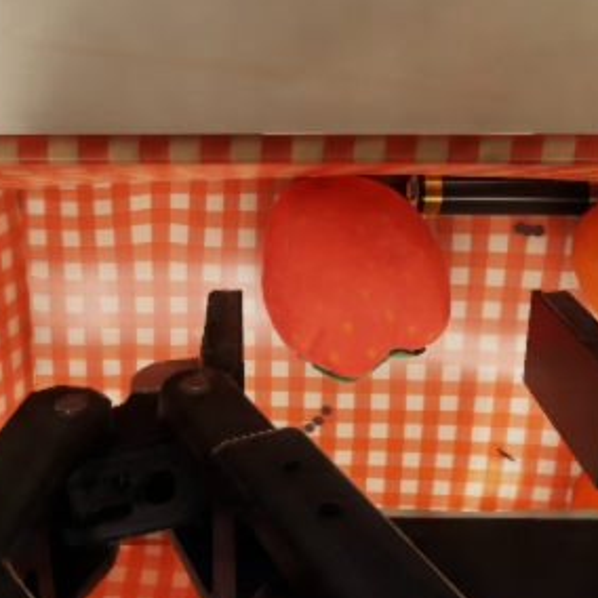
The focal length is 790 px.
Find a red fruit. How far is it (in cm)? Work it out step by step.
Location: (386, 291)
Edges: (265, 305), (435, 237)
Size in the image = sqrt((435 - 265)^2 + (305 - 237)^2) = 183 px
Real size: about 4.7 cm
Depth = focal length * real size / size in the image = 790 * 4.7 / 183 = 20.3 cm
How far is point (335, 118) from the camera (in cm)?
23.5
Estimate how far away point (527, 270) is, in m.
0.233
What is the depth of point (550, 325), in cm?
15.1
